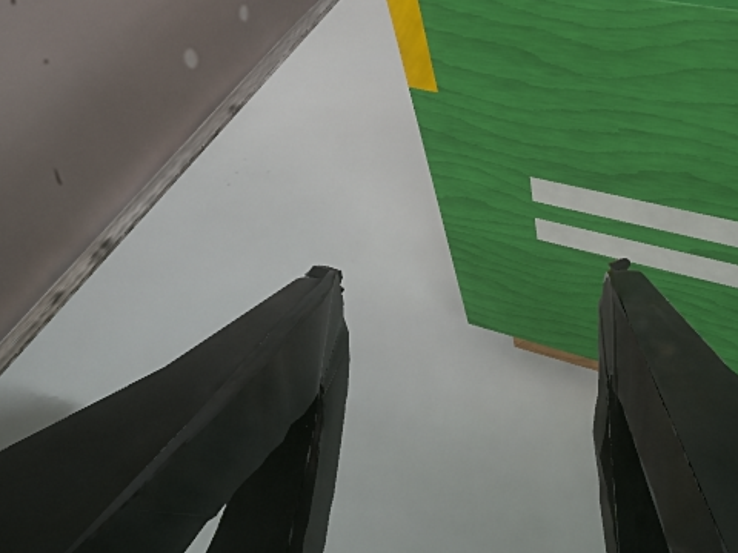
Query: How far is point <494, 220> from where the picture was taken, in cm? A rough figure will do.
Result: 19
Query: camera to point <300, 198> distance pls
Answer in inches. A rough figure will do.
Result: 13
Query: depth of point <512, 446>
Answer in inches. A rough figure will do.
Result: 9
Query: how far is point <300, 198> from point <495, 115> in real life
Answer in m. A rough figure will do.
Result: 0.18
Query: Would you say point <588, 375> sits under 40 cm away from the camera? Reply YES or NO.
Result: YES.
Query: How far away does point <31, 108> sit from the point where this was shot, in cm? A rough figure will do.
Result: 37
